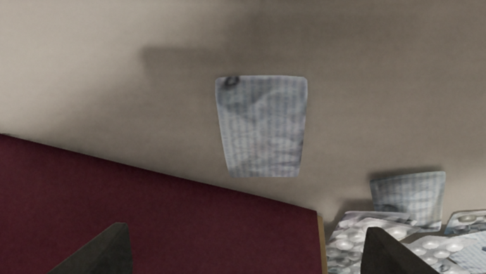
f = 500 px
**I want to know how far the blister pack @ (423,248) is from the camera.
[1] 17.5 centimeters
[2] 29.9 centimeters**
2

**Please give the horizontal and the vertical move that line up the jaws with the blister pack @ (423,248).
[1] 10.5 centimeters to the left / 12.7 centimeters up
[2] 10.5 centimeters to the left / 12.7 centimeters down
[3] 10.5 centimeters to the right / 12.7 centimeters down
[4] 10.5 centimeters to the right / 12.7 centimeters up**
3

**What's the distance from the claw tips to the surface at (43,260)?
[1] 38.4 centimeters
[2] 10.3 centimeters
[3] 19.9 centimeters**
2

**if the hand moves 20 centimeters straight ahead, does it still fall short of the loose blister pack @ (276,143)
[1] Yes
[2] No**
2

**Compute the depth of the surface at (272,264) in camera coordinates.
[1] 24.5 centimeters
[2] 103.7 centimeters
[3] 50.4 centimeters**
1

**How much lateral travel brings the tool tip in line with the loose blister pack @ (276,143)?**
1.2 centimeters to the right.

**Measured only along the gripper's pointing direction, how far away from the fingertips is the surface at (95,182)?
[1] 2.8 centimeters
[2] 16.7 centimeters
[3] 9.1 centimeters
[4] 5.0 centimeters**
3

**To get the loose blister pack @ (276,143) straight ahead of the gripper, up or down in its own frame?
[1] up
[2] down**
2

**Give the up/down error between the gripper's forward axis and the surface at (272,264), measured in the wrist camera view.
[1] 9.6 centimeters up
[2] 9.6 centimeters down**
2

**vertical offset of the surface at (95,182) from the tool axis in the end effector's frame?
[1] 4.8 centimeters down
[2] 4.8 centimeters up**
1

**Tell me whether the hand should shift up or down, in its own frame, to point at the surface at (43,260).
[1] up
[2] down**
2

